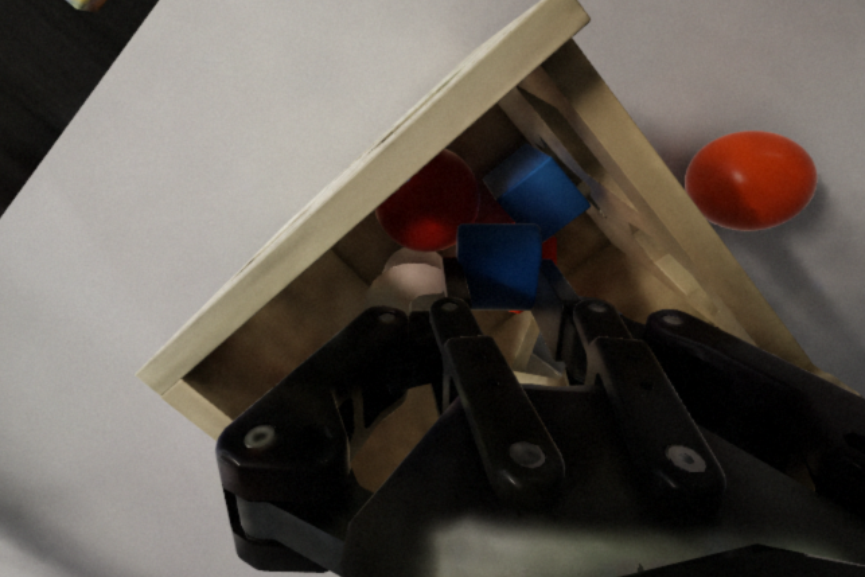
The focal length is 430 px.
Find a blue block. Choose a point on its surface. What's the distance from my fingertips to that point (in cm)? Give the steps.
Where the fingertips would meet: pixel (494, 282), depth ≈ 17.1 cm
Blue block: pixel (499, 258), depth ≈ 15.8 cm
Forward = object depth − fingertip depth = 15.8 − 17.1 = -1.3 cm
Right of the fingertips ≈ 0.0 cm
Down from the fingertips ≈ -1.0 cm
Straight-line distance = √(forward² + right² + down²) = √((-1.3)² + 0.0² + (-1.0)²) = 1.6 cm
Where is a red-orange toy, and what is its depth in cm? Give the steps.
Position in the image: (767, 180)
Edges: (751, 130), (751, 231)
Size in pixels = 231 − 130 = 101 px
Real size ≈ 4.9 cm
Depth = focal length × real size ÷ size in pixels = 430 × 4.9 ÷ 101 = 20.9 cm
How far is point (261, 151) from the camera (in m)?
0.237
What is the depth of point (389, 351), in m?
0.115
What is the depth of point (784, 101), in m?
0.231
